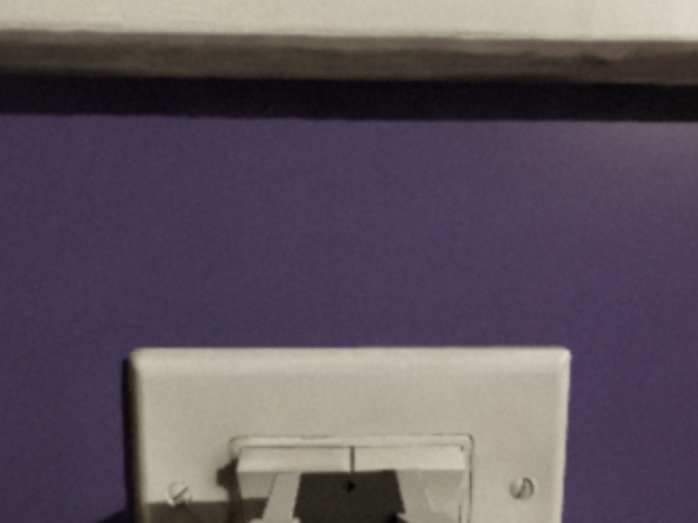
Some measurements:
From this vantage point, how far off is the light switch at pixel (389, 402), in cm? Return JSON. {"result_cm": 11.1}
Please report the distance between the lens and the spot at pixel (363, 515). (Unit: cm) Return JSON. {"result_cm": 6.5}
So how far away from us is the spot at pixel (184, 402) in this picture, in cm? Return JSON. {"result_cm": 11.0}
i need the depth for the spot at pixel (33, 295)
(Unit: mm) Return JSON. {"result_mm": 115}
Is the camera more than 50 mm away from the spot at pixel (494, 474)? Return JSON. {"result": true}
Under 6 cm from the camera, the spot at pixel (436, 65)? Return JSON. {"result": false}
